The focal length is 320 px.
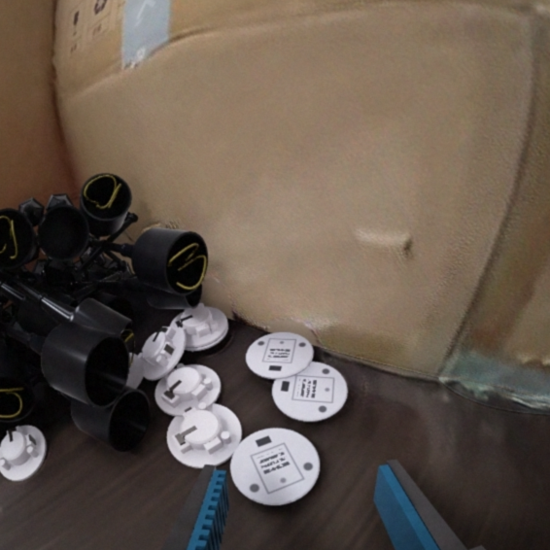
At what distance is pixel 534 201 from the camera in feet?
0.259

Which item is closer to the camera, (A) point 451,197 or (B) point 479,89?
(B) point 479,89

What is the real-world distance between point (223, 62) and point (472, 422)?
0.698 ft

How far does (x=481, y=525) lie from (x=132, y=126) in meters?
0.278

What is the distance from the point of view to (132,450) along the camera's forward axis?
0.439 ft

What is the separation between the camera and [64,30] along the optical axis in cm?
18.1

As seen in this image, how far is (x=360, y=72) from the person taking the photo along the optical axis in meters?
0.088

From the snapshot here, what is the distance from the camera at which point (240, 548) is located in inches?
3.72

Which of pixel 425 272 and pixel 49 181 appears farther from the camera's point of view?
pixel 49 181

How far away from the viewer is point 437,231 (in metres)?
0.110

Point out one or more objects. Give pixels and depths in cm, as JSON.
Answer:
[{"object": "round white disc", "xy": [281, 455], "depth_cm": 12.4}, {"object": "loose white lid", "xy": [176, 383], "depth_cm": 15.9}]

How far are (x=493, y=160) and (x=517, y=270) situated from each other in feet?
0.153

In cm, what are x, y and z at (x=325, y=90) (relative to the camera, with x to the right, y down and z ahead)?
(1.8, -6.6, 9.9)

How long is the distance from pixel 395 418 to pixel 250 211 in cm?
13.0

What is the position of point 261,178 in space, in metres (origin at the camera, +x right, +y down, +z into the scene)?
(-0.006, -0.043, 0.136)

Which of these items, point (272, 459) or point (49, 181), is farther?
point (49, 181)

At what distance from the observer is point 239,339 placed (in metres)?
0.204

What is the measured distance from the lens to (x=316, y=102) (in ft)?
0.338
